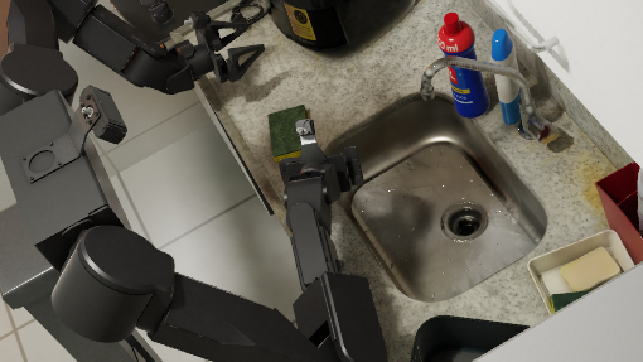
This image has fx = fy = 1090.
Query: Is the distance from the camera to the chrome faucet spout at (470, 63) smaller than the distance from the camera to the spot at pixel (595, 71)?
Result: nope
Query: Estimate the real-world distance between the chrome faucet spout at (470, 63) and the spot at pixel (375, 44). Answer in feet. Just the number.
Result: 1.5
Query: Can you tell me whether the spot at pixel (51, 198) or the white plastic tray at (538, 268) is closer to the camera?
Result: spot at pixel (51, 198)
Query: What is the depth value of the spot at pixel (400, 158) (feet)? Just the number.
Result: 7.1
